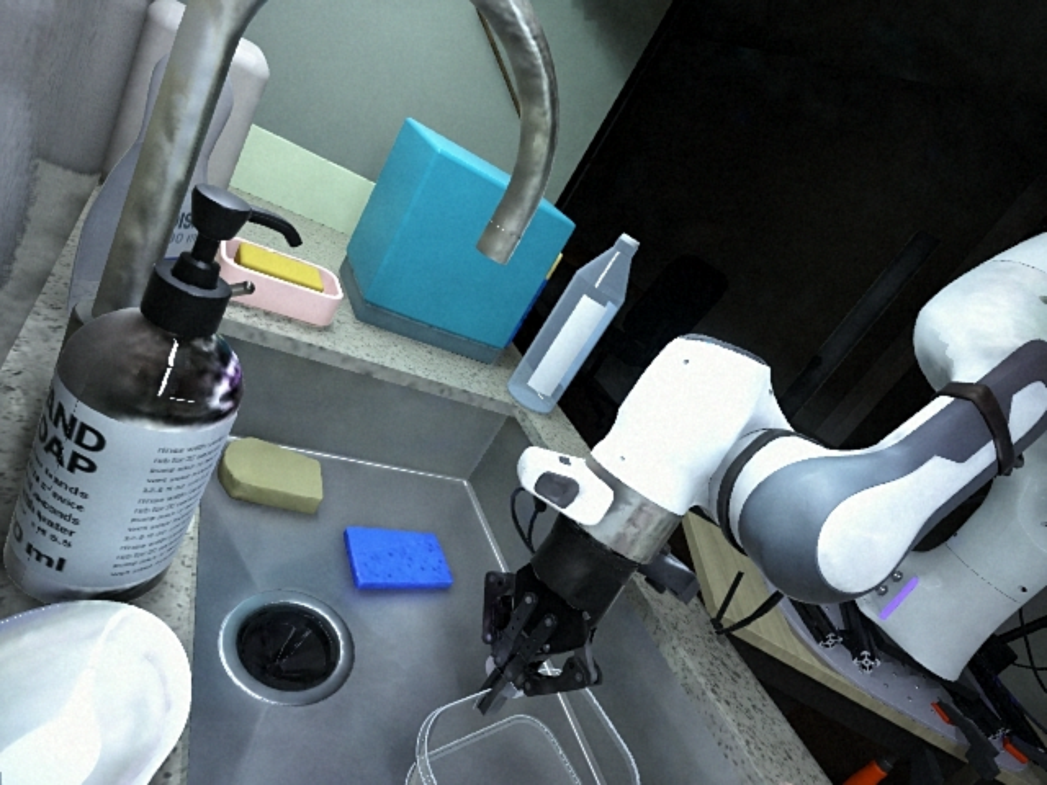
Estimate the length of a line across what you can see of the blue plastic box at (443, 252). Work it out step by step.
Real span ≈ 25.0 cm
Opposite edges: (397, 334), (493, 167)
Span in pixels = sqrt((493 - 397)^2 + (334 - 167)^2) = 193 px
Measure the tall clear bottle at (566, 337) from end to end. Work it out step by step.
Real span ≈ 25.8 cm
Opposite edges: (523, 405), (631, 238)
Span in pixels = sqrt((631 - 523)^2 + (405 - 238)^2) = 199 px
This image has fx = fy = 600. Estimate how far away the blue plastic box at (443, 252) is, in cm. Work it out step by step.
Distance = focal length * real span / span in pixels = 600 * 25.0 / 193 = 77.7 cm
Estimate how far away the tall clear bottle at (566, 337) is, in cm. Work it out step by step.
Distance = focal length * real span / span in pixels = 600 * 25.8 / 199 = 77.8 cm
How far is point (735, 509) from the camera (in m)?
0.43
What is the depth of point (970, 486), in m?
0.40
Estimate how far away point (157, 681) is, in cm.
27.4
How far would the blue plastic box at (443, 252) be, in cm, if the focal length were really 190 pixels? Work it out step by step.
Distance = focal length * real span / span in pixels = 190 * 25.0 / 193 = 24.6 cm
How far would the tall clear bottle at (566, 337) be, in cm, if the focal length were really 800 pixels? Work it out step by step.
Distance = focal length * real span / span in pixels = 800 * 25.8 / 199 = 103.7 cm
